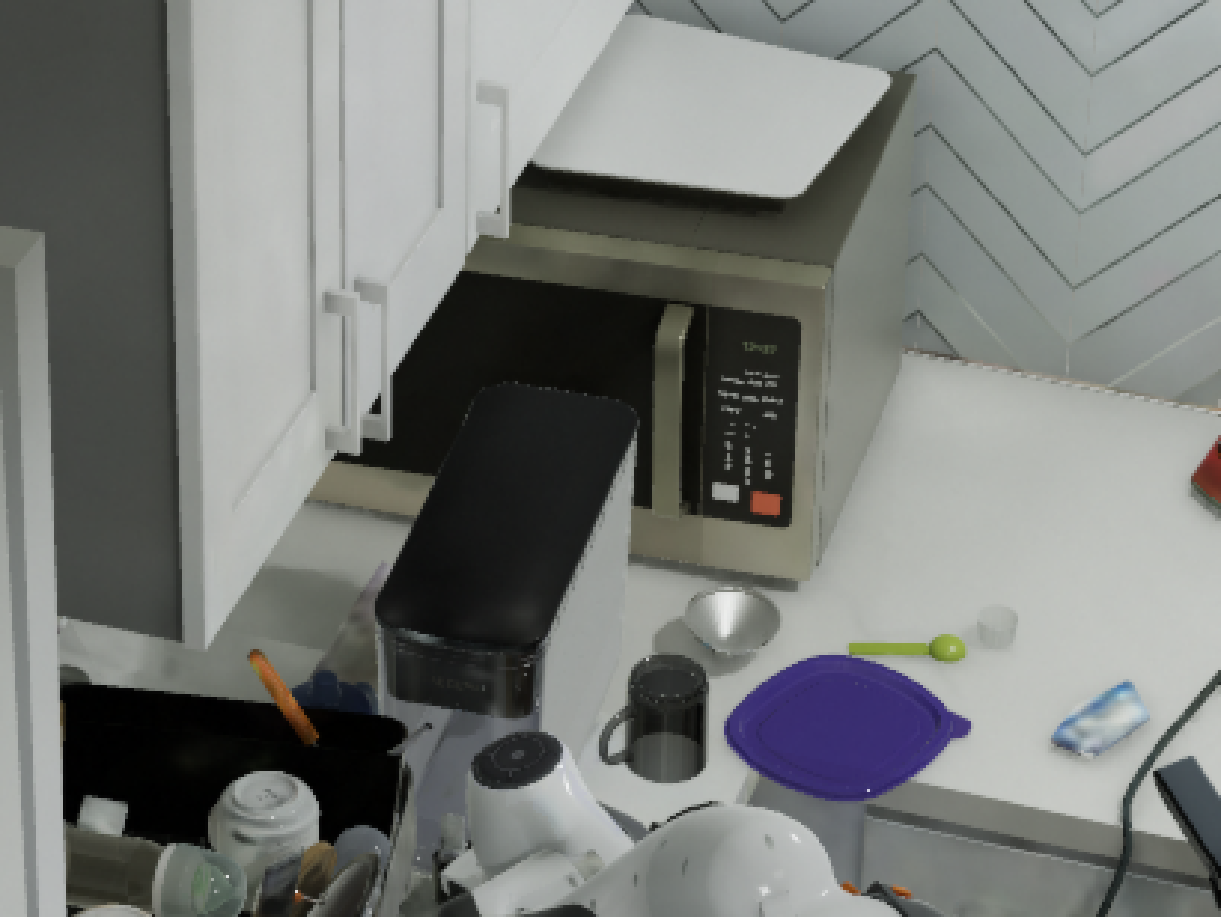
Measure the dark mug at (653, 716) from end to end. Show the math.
Physical size ~ 10.8 cm
Endpoints: (653, 655), (653, 783)
Size in the image = 783 - 655 = 128 px
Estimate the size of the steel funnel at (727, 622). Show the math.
Physical size ~ 8.6 cm
Endpoints: (684, 622), (779, 622)
Size in the image = 779 - 684 = 95 px
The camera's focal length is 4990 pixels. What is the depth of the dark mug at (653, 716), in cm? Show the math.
Depth = focal length * physical size / size in the image = 4990 * 10.8 / 128 = 421.0 cm
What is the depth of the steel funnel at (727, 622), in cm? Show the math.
Depth = focal length * physical size / size in the image = 4990 * 8.6 / 95 = 451.7 cm
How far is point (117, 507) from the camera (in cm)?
376.3
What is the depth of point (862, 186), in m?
4.451
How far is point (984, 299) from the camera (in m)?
4.754
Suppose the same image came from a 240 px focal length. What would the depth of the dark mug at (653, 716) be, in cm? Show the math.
Depth = focal length * physical size / size in the image = 240 * 10.8 / 128 = 20.2 cm
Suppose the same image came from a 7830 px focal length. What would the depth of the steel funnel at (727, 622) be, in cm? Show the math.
Depth = focal length * physical size / size in the image = 7830 * 8.6 / 95 = 708.8 cm
